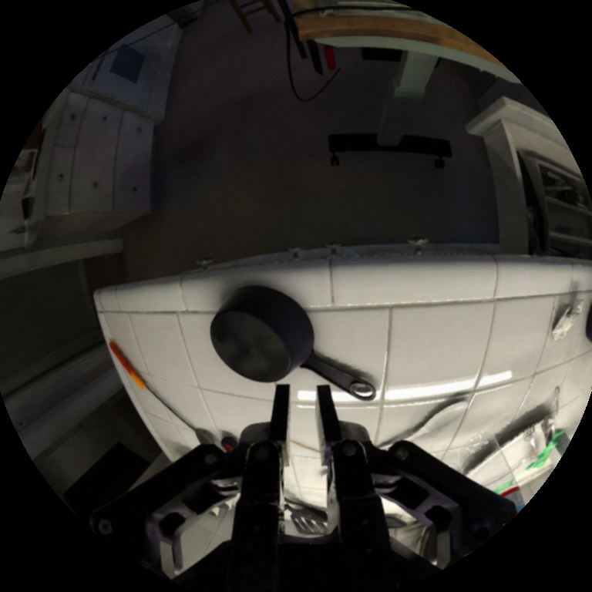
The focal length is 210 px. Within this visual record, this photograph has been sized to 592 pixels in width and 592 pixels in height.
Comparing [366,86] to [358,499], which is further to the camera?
[366,86]

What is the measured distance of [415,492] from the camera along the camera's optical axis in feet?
0.16

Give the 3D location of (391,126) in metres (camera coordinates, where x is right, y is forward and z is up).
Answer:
(0.367, 0.586, 0.656)

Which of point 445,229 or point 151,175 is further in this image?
point 151,175

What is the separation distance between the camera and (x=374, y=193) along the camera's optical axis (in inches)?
37.01

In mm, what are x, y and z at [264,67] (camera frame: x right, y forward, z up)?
(-211, 820, 1508)

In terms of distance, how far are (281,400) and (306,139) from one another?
1.22 m

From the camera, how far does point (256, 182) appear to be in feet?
3.46

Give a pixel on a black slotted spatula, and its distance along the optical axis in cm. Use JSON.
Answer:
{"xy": [298, 526], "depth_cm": 27.6}

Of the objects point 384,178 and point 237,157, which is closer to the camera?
point 384,178

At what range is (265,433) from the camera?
0.242 feet

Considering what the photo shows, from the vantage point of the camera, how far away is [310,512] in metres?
0.28

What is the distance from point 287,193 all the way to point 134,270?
1.41 meters

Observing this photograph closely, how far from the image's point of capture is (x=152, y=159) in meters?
1.13

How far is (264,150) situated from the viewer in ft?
3.27

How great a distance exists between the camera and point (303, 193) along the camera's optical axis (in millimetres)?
1020

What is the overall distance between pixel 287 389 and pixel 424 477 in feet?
0.24

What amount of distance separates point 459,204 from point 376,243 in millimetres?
538
